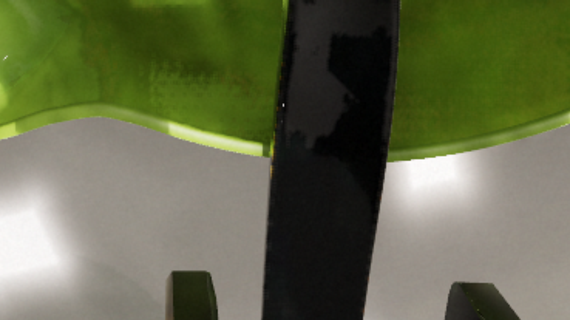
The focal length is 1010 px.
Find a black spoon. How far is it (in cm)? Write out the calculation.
Position in the image: (342, 62)
Edge pixels: (266, 226), (375, 236)
Size in pixels = √((375 - 266)² + (236 - 226)²) = 109 px
Real size ≈ 1.9 cm
Distance from the camera = focal length · real size / size in pixels = 1010 · 1.9 / 109 = 17.6 cm
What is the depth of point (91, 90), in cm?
17.7
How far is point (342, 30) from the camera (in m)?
0.168
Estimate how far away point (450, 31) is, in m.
0.201
